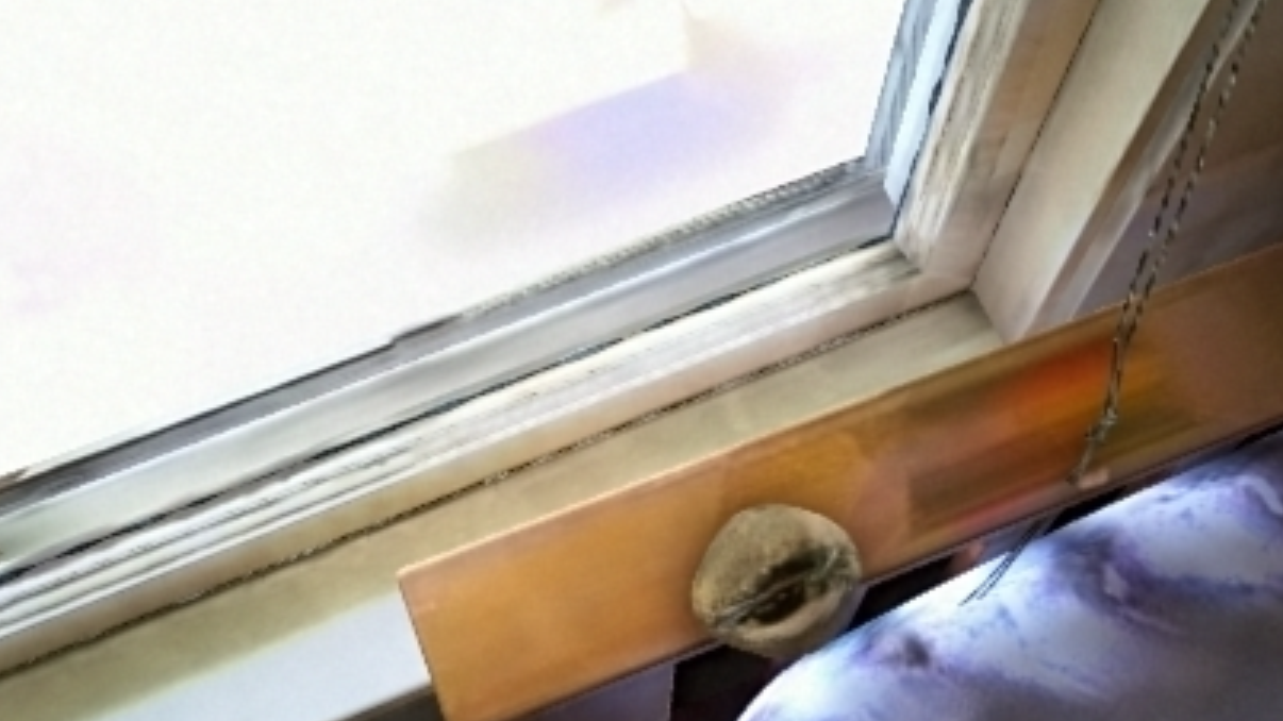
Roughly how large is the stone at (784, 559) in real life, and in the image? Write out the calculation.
Real size ~ 5.3 cm
Opposite edges: (746, 650), (806, 510)
Size in the image = sqrt((806 - 746)**2 + (650 - 510)**2) = 152 px
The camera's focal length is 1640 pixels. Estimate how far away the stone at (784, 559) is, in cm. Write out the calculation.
Distance = focal length * real size / size in the image = 1640 * 5.3 / 152 = 57.2 cm
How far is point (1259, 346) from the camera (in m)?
0.63
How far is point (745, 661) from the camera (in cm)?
130.1
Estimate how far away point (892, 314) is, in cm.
86.7
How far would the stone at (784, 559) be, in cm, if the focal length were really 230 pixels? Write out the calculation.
Distance = focal length * real size / size in the image = 230 * 5.3 / 152 = 8.0 cm
